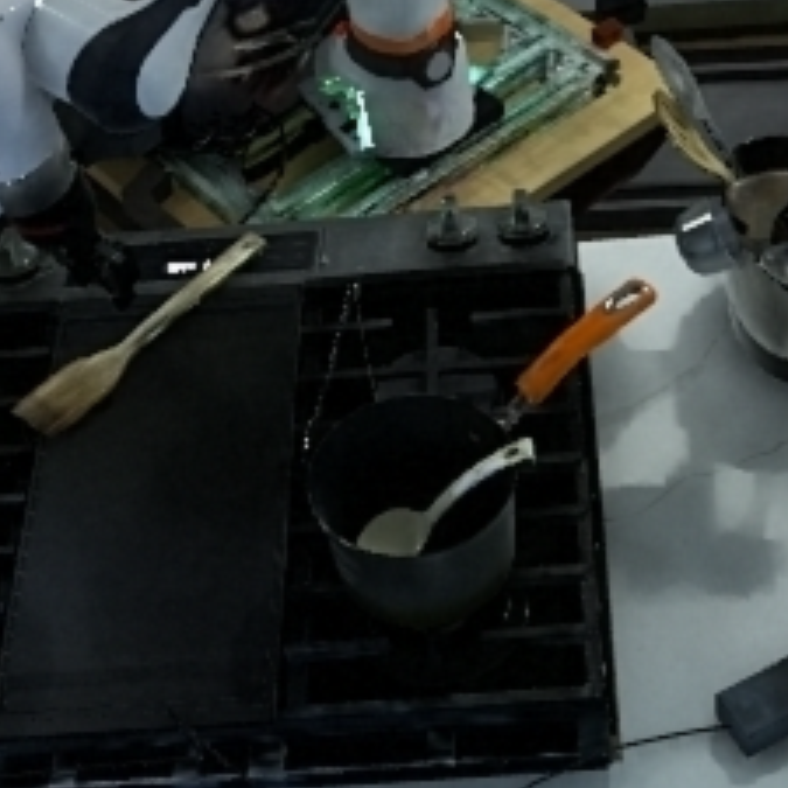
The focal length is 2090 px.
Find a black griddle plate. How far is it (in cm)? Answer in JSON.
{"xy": [148, 502], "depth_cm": 183.5}
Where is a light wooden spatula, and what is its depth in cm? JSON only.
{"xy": [47, 418], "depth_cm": 190.5}
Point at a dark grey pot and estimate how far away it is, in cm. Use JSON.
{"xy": [446, 583], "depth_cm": 166.3}
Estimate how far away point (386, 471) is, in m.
1.79
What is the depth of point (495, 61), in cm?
252.1
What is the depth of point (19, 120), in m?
1.67
